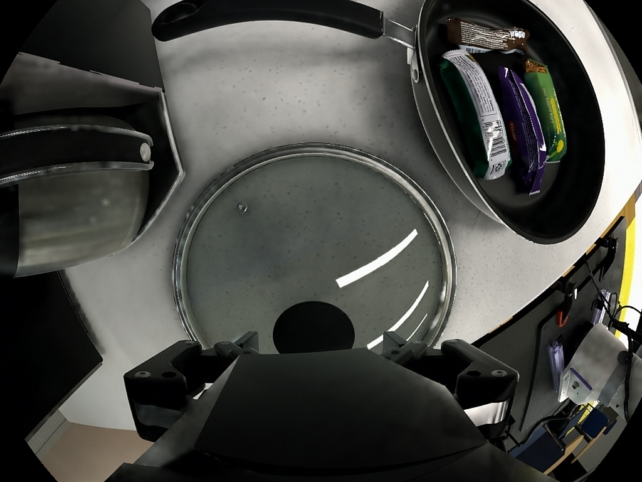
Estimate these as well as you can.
(1) How much distance separates the camera from the purple wrapped snack bar at pixel (523, 142) (cm)? Tell me briefly.
Solution: Maybe 17.5 cm.
(2) which one closer to camera, the dark brown wrapped snack bar at pixel (488, 41) or the surface at (74, 121)? Answer in a sentence.
Solution: The surface at (74, 121) is in front.
(3) Work out how much farther the surface at (585, 259) lies from the camera than the surface at (123, 54) does. Give it in cm. Tell me briefly.
Solution: Around 17.7 cm, I think.
(4) So how far is the purple wrapped snack bar at pixel (523, 142) from the surface at (350, 125) (cm)? Tell me briefly.
Solution: Somewhere around 18.0 cm.
